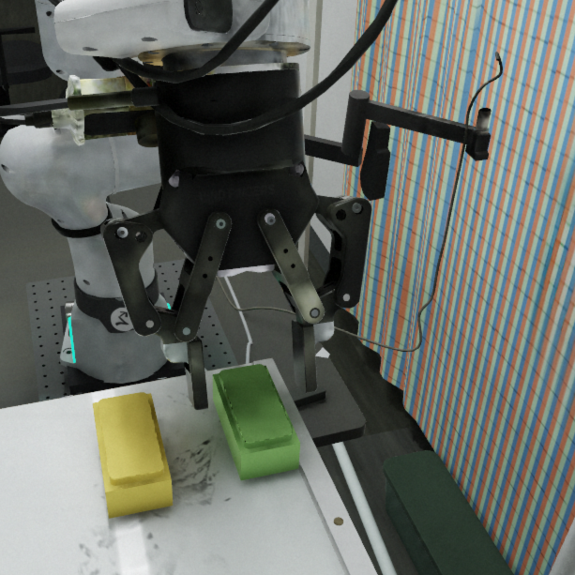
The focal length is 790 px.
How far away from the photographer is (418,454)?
2.141 metres

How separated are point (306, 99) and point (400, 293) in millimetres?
1927

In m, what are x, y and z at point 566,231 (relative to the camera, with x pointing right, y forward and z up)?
(0.519, 1.485, 0.105)

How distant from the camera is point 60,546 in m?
0.376

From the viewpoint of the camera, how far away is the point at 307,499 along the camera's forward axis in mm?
406

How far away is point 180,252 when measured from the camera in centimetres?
153.9

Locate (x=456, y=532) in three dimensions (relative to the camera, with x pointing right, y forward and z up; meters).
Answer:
(0.410, 1.932, -0.595)

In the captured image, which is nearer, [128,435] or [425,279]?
[128,435]

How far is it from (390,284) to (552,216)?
0.792 meters

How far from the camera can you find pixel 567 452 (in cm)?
157.9

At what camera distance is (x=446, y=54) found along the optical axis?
1836 mm

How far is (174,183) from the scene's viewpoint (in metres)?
0.391

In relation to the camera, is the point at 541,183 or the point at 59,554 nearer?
the point at 59,554

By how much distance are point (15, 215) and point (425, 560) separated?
4.102 feet

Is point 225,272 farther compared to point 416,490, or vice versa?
point 416,490

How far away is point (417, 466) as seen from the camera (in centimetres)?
210.4

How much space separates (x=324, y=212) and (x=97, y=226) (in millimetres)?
644
